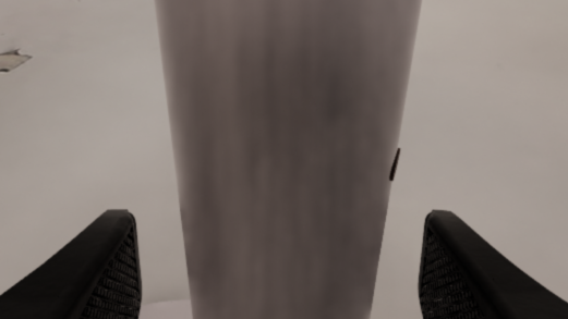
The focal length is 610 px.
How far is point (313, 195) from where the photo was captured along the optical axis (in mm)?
68

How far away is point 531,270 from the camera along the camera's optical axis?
0.962 ft

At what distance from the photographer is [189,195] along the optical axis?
0.251 feet

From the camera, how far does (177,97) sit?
2.59 inches

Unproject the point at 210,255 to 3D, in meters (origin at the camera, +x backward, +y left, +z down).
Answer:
(-0.081, 0.009, 0.012)

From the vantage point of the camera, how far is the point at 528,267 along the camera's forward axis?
0.294 m

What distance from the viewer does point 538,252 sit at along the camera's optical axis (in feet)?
0.986

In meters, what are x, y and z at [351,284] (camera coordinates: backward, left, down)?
(-0.084, -0.009, 0.017)

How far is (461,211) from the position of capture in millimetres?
319

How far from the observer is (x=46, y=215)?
31.7 centimetres

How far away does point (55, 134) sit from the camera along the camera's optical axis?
0.357 metres

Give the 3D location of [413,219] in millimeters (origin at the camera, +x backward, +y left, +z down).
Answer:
(-315, -67, 31)

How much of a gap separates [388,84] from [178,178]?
0.101 feet

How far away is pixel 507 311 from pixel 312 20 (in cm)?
5.7

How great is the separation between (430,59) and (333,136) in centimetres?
36.9
